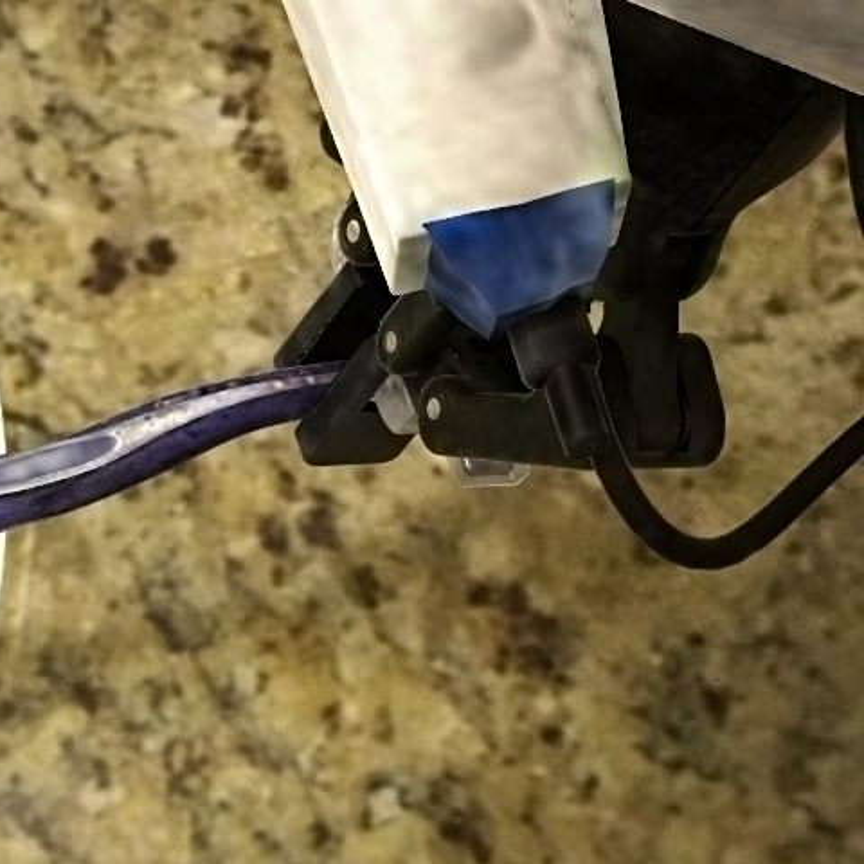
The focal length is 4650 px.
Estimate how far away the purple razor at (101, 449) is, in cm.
89.2
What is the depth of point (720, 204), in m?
0.788
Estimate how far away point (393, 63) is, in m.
0.700
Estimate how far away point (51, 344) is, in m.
0.963
